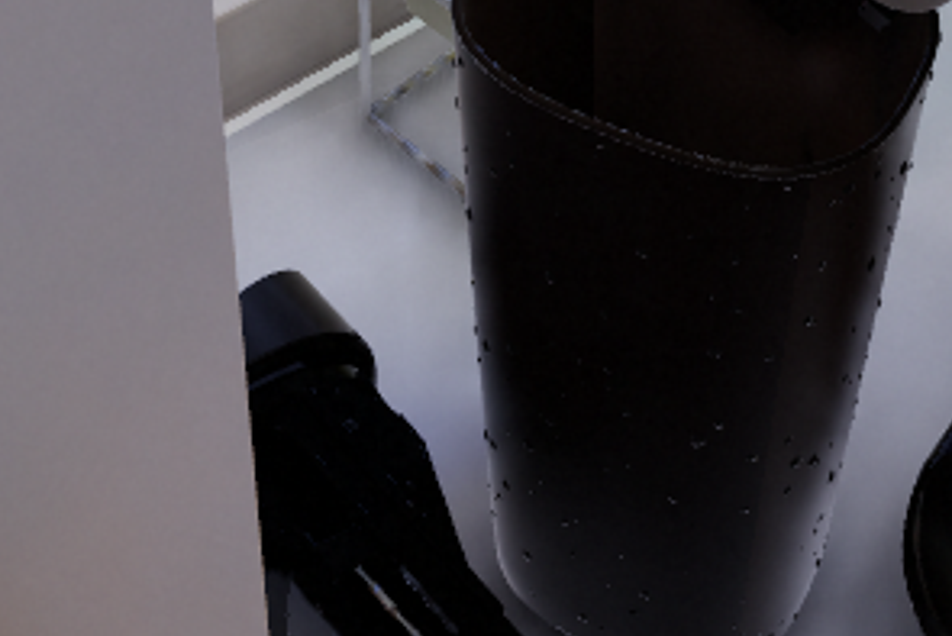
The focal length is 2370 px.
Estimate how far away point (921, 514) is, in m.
0.744
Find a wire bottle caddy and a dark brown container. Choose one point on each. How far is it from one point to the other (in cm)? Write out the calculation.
Wire bottle caddy: at (369, 111), depth ≈ 94.6 cm
Dark brown container: at (695, 321), depth ≈ 63.2 cm
Gap across the image ≈ 8.9 cm
Depth gap = 94.6 - 63.2 = 31.4 cm
Total distance = √(gap across the image² + depth gap²) = √(8.9² + 31.4²) = 32.6 cm
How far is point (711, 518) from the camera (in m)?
0.700
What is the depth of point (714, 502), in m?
0.693
